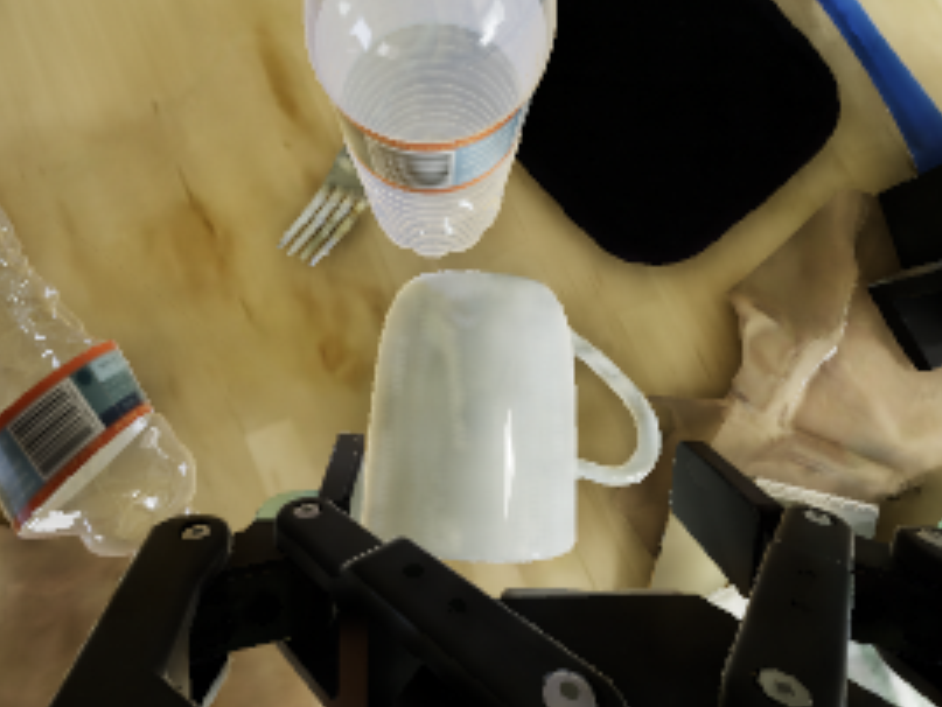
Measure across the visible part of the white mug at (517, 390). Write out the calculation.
True size ≈ 9.9 cm
Edge pixels: (502, 563), (528, 276)
Apparent size = √((528 − 502)² + (563 − 276)²) = 288 px
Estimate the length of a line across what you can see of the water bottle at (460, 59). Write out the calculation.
True size ≈ 5.9 cm
Edge pixels: (308, 59), (549, 59)
Apparent size = 549 − 308 = 241 px
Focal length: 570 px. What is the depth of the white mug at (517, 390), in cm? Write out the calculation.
Depth = focal length × true size / apparent size = 570 × 9.9 / 288 = 19.6 cm
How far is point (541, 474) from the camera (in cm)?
19.3
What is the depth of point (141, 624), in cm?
7.6
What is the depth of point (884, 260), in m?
0.28
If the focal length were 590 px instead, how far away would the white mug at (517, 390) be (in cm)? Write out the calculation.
Depth = focal length × true size / apparent size = 590 × 9.9 / 288 = 20.3 cm
